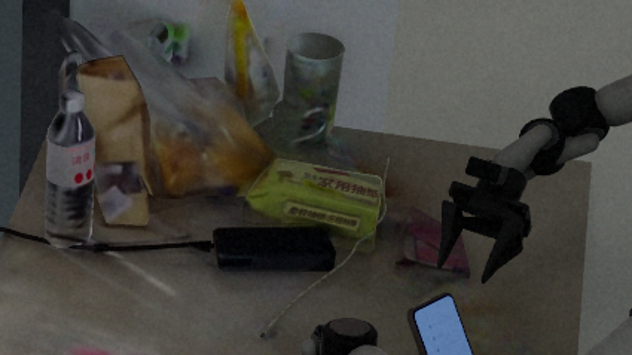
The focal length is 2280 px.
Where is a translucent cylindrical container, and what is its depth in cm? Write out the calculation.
Location: (313, 118)
Edge pixels: (299, 143), (315, 33)
Span in pixels = √((315 - 299)² + (143 - 33)²) = 111 px
Actual span ≈ 17.0 cm
Distance from the camera = focal length · actual span / span in pixels = 2280 · 17.0 / 111 = 349.2 cm
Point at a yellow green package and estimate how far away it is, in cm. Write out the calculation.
Location: (351, 198)
Edge pixels: (248, 191), (379, 215)
Span in pixels = √((379 - 248)² + (215 - 191)²) = 133 px
Actual span ≈ 19.2 cm
Distance from the camera = focal length · actual span / span in pixels = 2280 · 19.2 / 133 = 329.1 cm
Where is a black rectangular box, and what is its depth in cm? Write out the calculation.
Location: (292, 257)
Edge pixels: (214, 248), (334, 248)
Span in pixels = 334 - 214 = 120 px
Actual span ≈ 16.9 cm
Distance from the camera = focal length · actual span / span in pixels = 2280 · 16.9 / 120 = 321.1 cm
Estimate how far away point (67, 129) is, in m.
3.07
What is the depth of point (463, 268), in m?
3.24
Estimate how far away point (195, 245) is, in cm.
319.3
